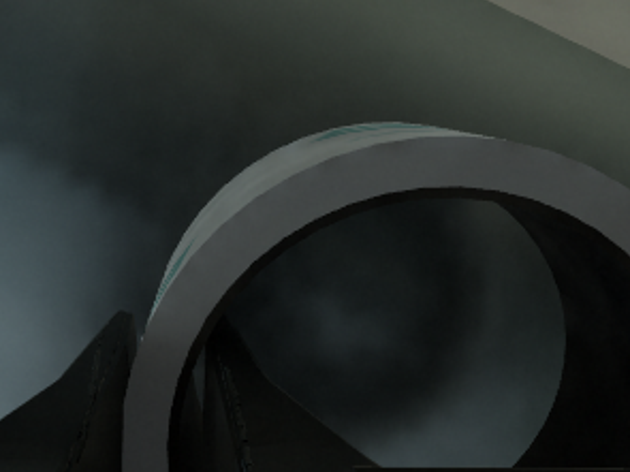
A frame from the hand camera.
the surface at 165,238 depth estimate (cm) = 20.5
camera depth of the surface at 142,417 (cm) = 12.8
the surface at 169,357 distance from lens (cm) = 12.7
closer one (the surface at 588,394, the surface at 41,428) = surface at 41,428
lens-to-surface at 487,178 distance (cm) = 12.7
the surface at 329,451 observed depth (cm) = 8.9
